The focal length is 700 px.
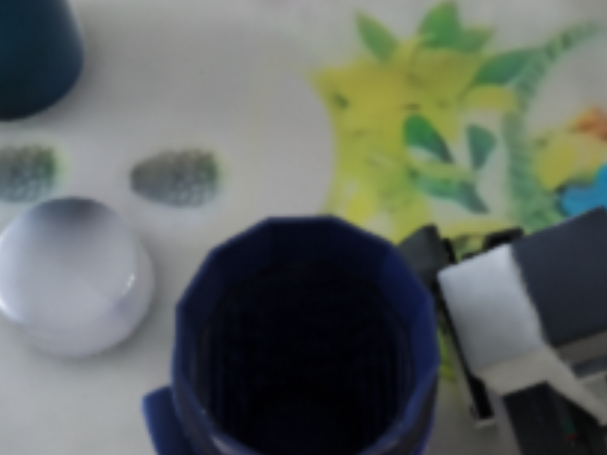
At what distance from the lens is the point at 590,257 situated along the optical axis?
169mm

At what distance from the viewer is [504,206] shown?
0.37 metres

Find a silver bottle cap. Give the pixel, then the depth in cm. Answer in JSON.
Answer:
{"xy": [81, 269], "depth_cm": 31.1}

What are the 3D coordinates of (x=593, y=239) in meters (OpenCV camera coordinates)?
(0.069, 0.003, 0.170)

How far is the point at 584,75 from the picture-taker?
15.94 inches

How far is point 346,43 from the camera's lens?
41.2 cm

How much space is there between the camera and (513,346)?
0.561 feet

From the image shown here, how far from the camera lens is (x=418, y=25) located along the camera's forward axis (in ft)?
1.37

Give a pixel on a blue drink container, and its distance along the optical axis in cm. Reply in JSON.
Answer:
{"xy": [334, 340], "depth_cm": 23.2}

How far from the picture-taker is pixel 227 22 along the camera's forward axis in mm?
417

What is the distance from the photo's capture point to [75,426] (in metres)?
0.31

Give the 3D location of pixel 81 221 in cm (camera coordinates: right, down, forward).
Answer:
(-10.2, -0.2, 32.1)
